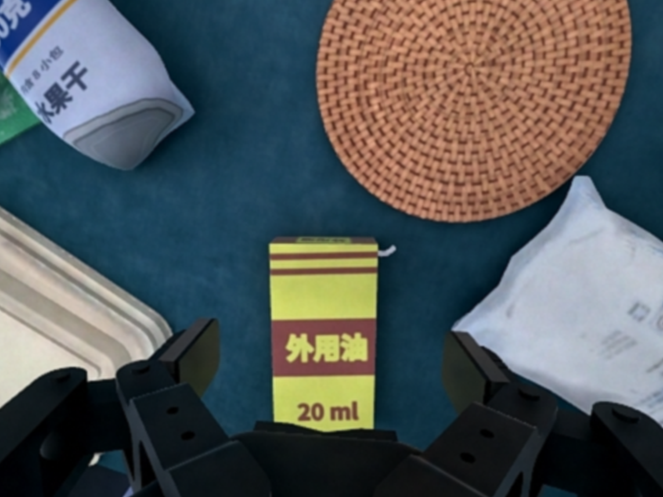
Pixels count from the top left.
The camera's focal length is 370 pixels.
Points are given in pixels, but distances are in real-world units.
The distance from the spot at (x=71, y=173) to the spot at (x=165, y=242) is 0.071 m.
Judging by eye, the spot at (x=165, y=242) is 0.225 m from the camera.
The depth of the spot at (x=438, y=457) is 0.067 m.
